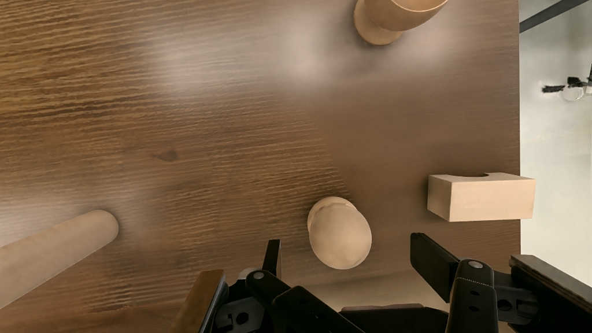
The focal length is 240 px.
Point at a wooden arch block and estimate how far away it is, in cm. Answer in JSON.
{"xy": [467, 194], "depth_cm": 17.0}
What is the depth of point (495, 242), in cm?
20.8
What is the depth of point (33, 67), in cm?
18.0
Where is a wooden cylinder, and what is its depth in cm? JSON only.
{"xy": [45, 254], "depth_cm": 14.0}
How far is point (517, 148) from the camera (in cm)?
19.6
